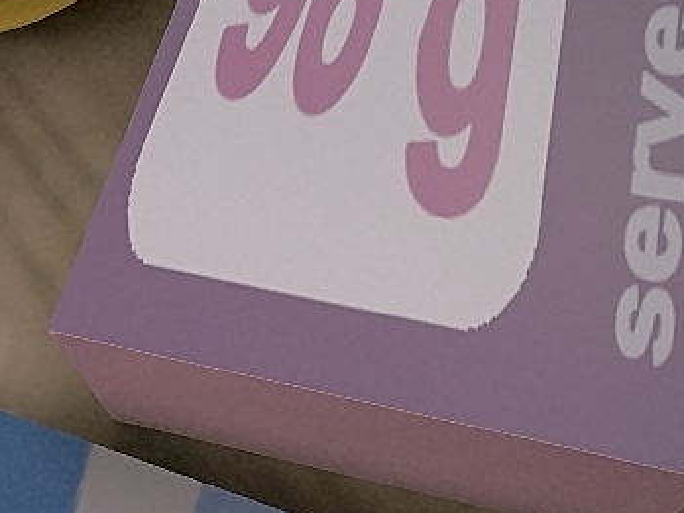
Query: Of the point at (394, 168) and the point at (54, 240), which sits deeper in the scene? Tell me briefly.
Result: The point at (54, 240), by depth.
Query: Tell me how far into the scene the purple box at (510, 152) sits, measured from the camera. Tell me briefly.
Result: 5.4 inches or so.
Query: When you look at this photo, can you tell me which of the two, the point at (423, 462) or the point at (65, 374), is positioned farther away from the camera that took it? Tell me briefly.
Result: The point at (65, 374).
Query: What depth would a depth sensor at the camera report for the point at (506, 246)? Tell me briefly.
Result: Approximately 5.2 inches.
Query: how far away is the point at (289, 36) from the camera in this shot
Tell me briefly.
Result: Roughly 5.6 inches.
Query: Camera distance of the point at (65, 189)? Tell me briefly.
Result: Maybe 7.0 inches.
